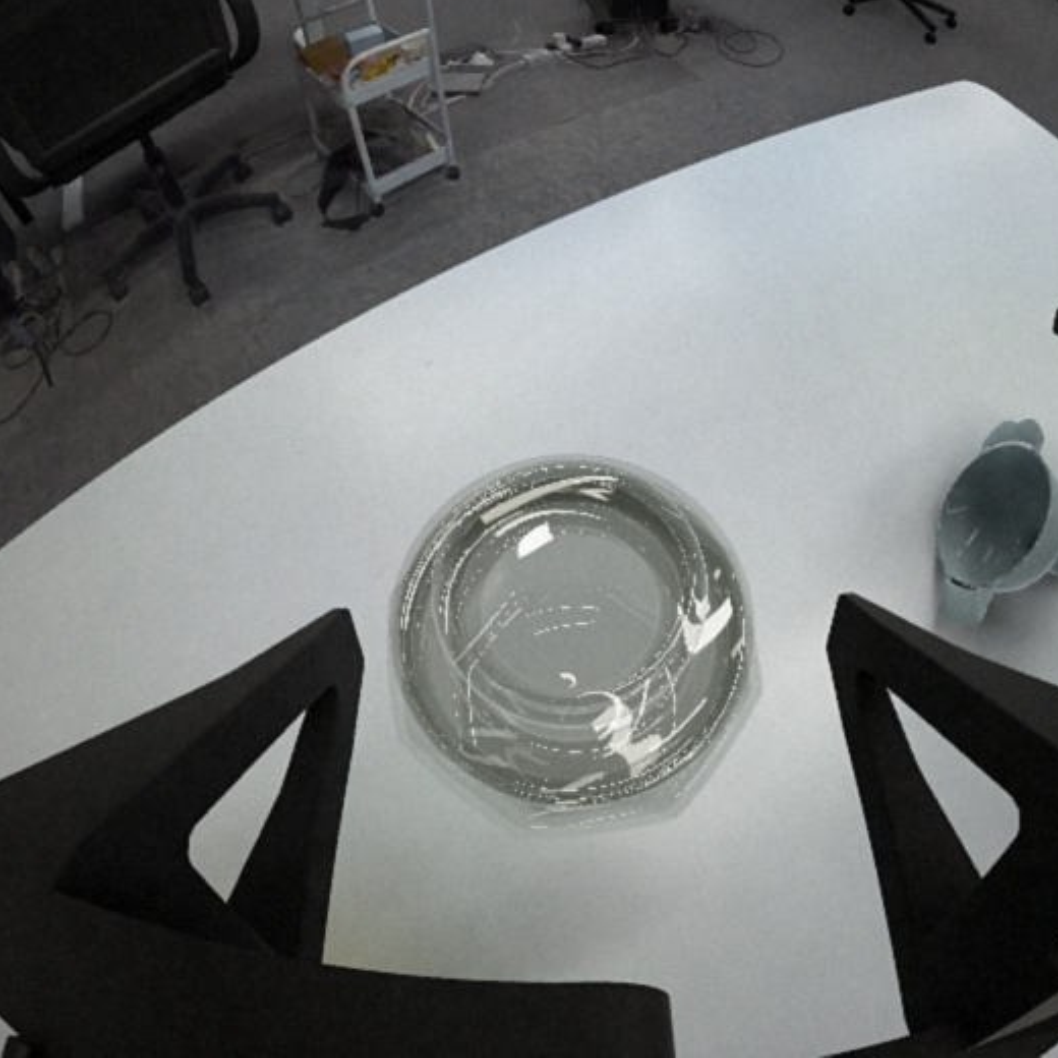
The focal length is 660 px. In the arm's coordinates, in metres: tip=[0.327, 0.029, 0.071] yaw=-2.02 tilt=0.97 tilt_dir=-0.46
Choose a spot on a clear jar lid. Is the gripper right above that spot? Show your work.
Clear jar lid: pixel (629, 580)
Where the gripper would land: (594, 651)
Error right in the image: about 0.008 m
Error up in the image: about 0.016 m
Image right, in the arm's axes = (cos(yaw), sin(yaw)) = (cos(-2.02), sin(-2.02)) = (-0.434, -0.901)
Image up, in the arm's axes = (-sin(yaw), cos(yaw)) = (0.901, -0.434)
Move = error right * image right + error up * image up = 0.008 * (-0.434, -0.901) + 0.016 * (0.901, -0.434) = (0.011, -0.014) m
Goal = tip + move = (0.327, 0.029) + (0.011, -0.014) = (0.338, 0.015) m
Distance to move = sqrt(0.011^2 + (-0.014)^2) = 0.018 m
Lined up (within 0.02 m)? 0.018 < 0.02, so yes
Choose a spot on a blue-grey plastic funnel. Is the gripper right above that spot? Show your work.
Blue-grey plastic funnel: pixel (983, 515)
Where the gripper would land: (594, 651)
Error right in the image: about 0.228 m
Error up in the image: about 0.096 m
Image right, in the arm's axes = (cos(yaw), sin(yaw)) = (cos(-2.02), sin(-2.02)) = (-0.434, -0.901)
Image up, in the arm's axes = (-sin(yaw), cos(yaw)) = (0.901, -0.434)
Move = error right * image right + error up * image up = 0.228 * (-0.434, -0.901) + 0.096 * (0.901, -0.434) = (-0.012, -0.247) m
Goal = tip + move = (0.327, 0.029) + (-0.012, -0.247) = (0.315, -0.218) m
Distance to move = sqrt((-0.012)^2 + (-0.247)^2) = 0.247 m
Lined up (within 0.02 m)? 0.247 >= 0.02, so no
